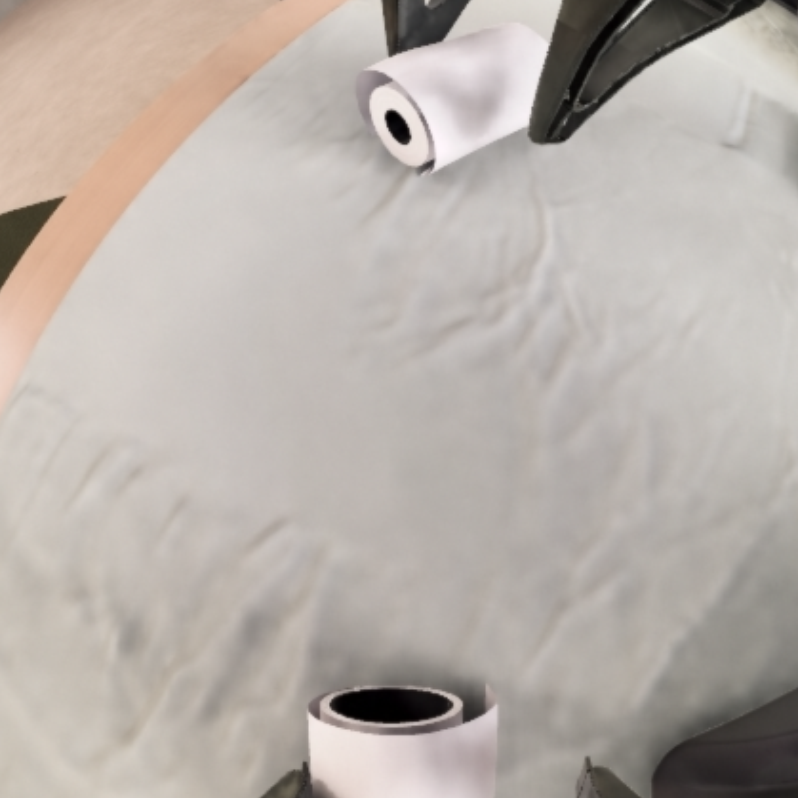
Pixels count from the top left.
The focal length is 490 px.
Input: For the fingers to point straight at pixel (x=139, y=124), how much horizontal and vertical travel is needed? [meters] A rough figure will do. Return JSON. Positive means right and down.
Output: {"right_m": -0.12, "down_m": -0.18}
Input: gripper to pixel (x=195, y=785): go left or go right? Return JSON.
Output: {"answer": "left"}
Input: What's the approach-axis offset to pixel (x=139, y=124) from the fingertips? [meters] A rough figure will do. Return JSON.
Output: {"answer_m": 0.10}
Input: How much up-down offset separates pixel (x=195, y=785) from the TCP's approach line in the tool frame? [meters] A rough figure will do. Return JSON. Positive means down.
Output: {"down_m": 0.02}
Input: How far must I push the gripper forward so the fingertips line up with pixel (x=195, y=785)? [meters] A rough figure will do. Return JSON.
Output: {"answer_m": 0.01}
